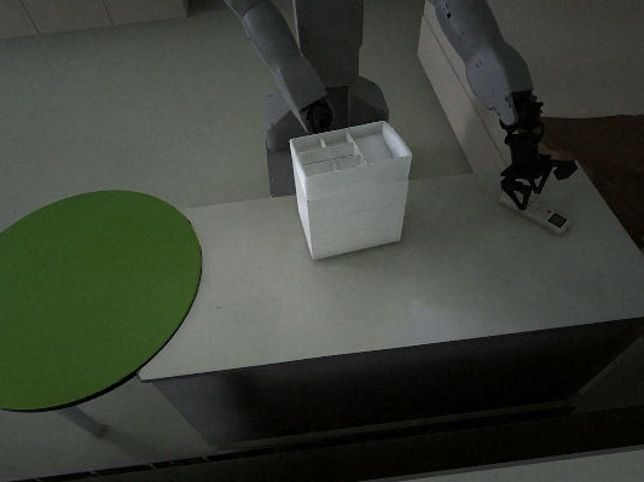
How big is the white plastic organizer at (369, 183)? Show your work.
True size ≈ 27.9 cm
Edge pixels: (344, 128), (368, 247)
Apparent size = √((368 - 344)² + (247 - 128)²) = 121 px
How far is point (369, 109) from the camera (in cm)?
170.8
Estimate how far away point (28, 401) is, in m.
0.905
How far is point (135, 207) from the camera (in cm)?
121.7
